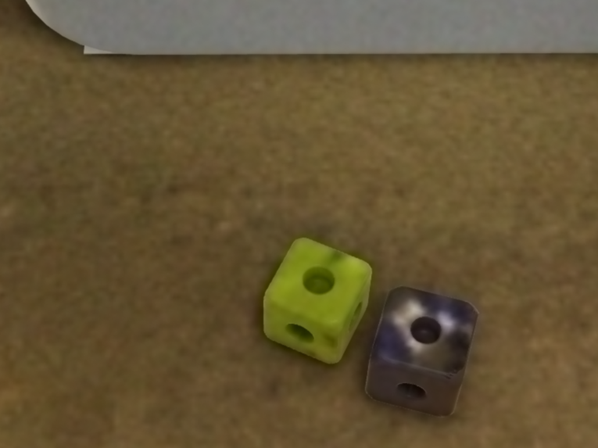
how wide would u say the dark purple patterned block at x=431, y=358 is
Around 1.4 inches across.
distance the yellow-green block at x=323, y=326 and the dark purple patterned block at x=431, y=358
~1.7 inches
Camera distance of the dark purple patterned block at x=431, y=358?
18.6 inches from the camera.
